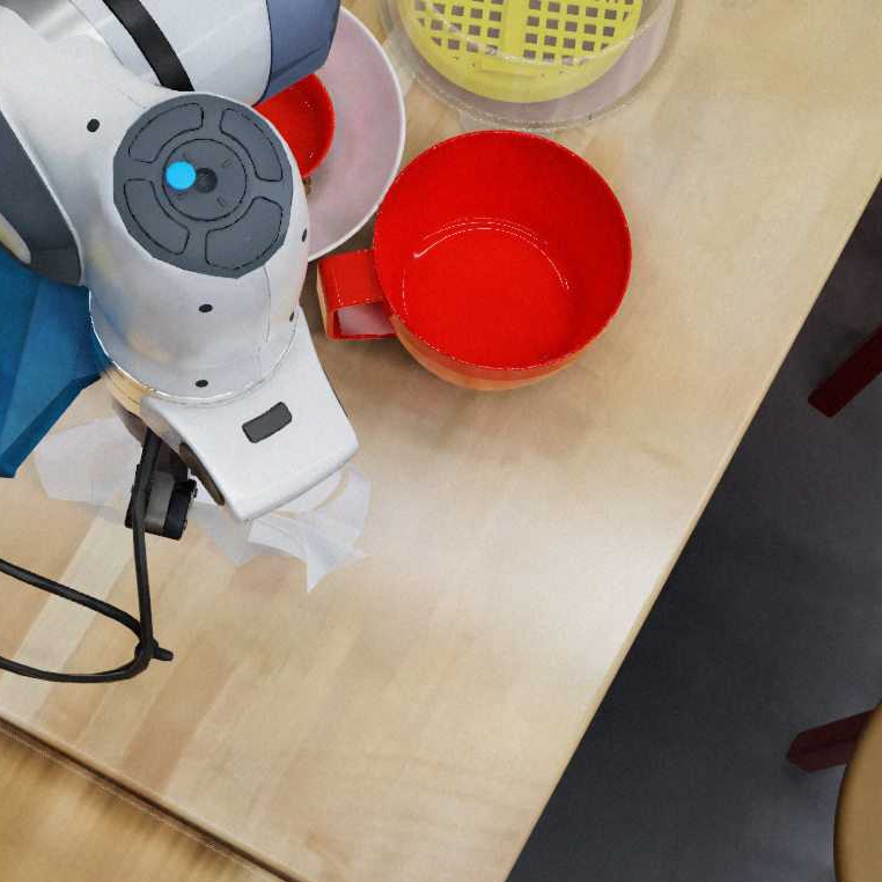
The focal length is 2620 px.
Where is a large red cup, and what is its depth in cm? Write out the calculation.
Position in the image: (484, 286)
Opposite edges: (377, 216), (620, 305)
Size in pixels = sqrt((620 - 377)**2 + (305 - 216)**2) = 259 px
Actual size ~ 13.7 cm
Distance from the camera = focal length * actual size / size in pixels = 2620 * 13.7 / 259 = 138.6 cm
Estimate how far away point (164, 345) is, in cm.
103.3
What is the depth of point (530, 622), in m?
1.396
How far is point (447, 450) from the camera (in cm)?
142.4
